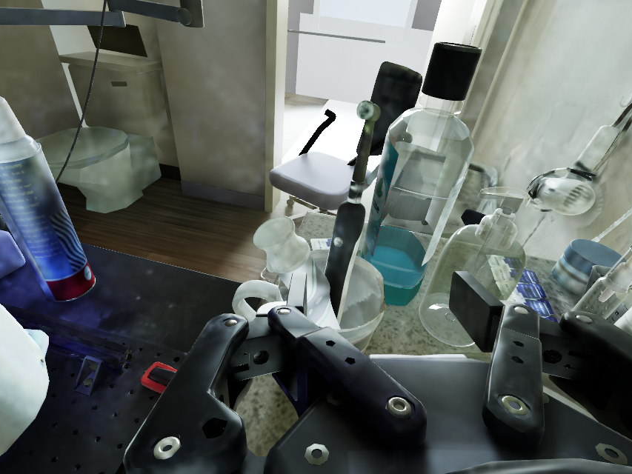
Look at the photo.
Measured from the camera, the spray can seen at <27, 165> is 37 centimetres away.
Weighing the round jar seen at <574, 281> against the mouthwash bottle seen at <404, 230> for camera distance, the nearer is the mouthwash bottle.
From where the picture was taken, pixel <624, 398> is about 9 centimetres away.
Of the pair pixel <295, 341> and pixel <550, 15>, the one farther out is pixel <550, 15>.
